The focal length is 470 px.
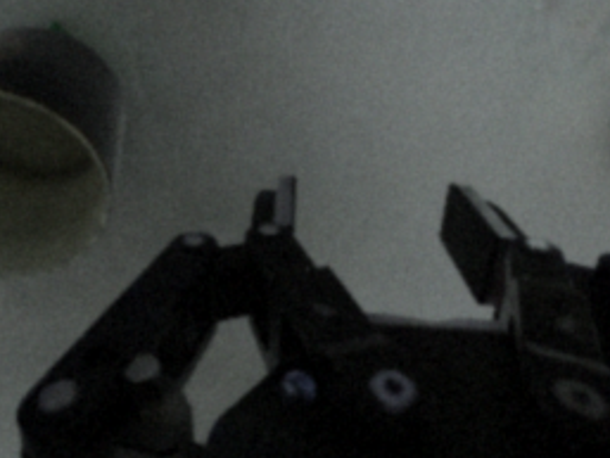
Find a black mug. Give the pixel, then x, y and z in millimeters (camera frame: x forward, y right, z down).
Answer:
(8, 162), at (245, -165, -39)

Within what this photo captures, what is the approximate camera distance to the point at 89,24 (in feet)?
0.84

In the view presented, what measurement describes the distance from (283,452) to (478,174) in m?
0.38

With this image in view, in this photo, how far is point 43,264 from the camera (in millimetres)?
205

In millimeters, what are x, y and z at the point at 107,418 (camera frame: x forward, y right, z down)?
(78, -32, 29)

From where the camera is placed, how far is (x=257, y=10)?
0.28 metres

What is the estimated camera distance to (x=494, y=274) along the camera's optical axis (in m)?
0.13

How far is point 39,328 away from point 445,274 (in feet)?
1.21

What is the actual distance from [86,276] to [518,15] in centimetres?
38.0

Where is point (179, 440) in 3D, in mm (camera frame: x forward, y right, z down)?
(77, -20, 31)

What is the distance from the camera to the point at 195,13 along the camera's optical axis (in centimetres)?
26.8

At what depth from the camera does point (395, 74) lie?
329 mm

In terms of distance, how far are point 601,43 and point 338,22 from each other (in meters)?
0.21

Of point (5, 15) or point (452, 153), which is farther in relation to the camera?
point (452, 153)

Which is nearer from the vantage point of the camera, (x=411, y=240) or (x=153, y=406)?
(x=153, y=406)

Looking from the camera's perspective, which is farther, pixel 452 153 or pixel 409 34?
pixel 452 153

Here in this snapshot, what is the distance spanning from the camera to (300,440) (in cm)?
7.1

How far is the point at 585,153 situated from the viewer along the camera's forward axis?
1.385ft
